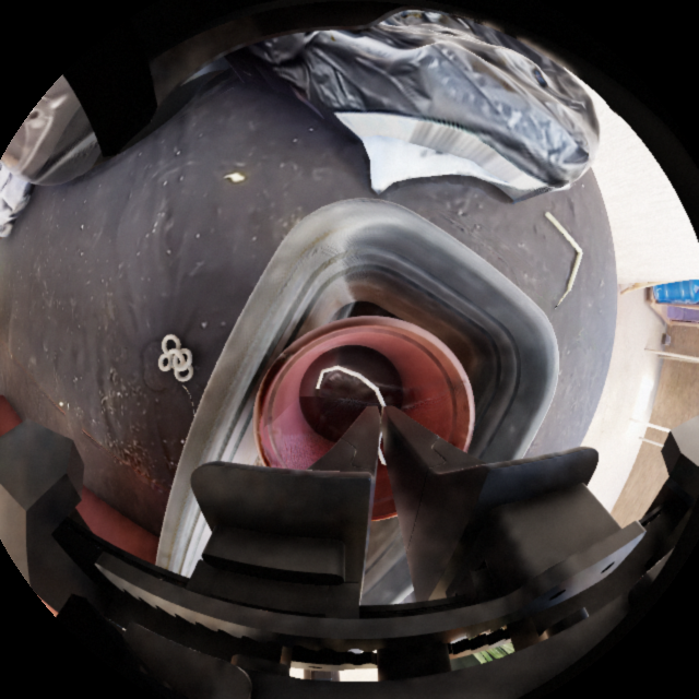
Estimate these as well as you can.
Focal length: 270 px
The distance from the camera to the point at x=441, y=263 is 10.0 cm.
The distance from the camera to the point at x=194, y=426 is 9.7 cm.
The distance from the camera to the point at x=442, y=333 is 16.6 cm.
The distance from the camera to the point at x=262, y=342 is 10.3 cm.
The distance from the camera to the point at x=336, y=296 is 14.7 cm.
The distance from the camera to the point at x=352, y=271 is 12.4 cm.
